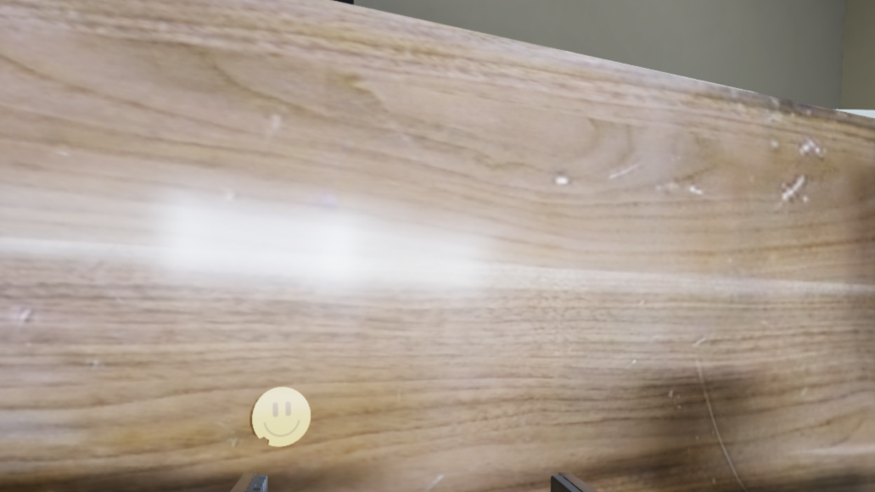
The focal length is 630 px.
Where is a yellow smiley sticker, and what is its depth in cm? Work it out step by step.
Pixel: (275, 410)
Edges: (281, 386), (281, 445)
Apparent span = 445 - 386 = 59 px
Actual span: about 2.5 cm
Distance = focal length * actual span / apparent span = 630 * 2.5 / 59 = 26.7 cm
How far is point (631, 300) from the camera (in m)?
0.338
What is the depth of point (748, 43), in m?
1.596
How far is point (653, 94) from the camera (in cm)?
33.8
